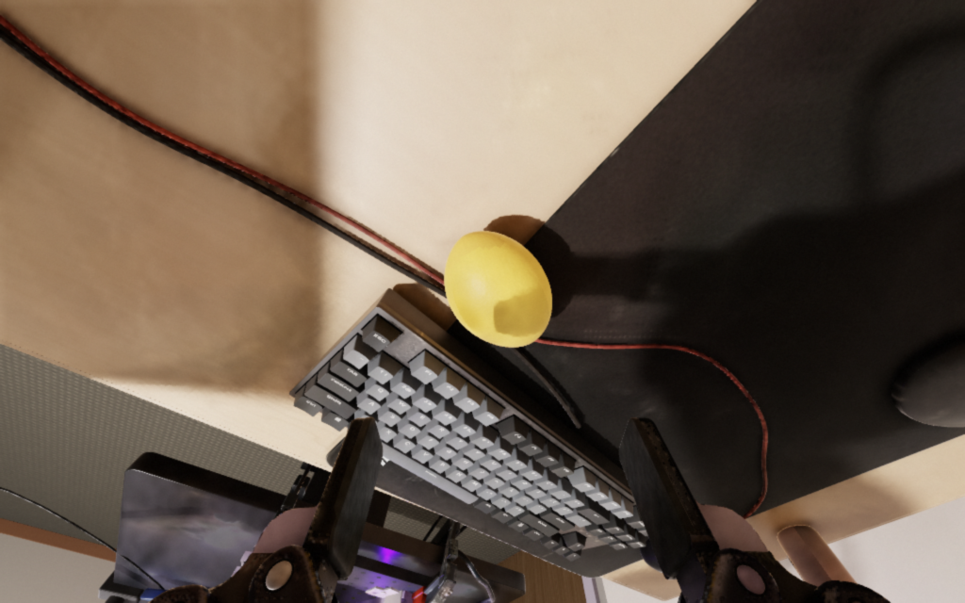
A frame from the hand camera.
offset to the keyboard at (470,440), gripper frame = Left by 16 mm; down by 122 mm; forward by 70 mm.
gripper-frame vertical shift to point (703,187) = Up by 58 mm.
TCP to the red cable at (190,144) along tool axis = 112 mm.
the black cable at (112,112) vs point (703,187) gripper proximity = Point (703,187).
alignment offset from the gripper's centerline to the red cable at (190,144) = Left by 167 mm; up by 79 mm.
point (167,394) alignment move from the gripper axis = Left by 287 mm; down by 122 mm.
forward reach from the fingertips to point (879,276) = 97 mm.
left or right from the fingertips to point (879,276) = Right.
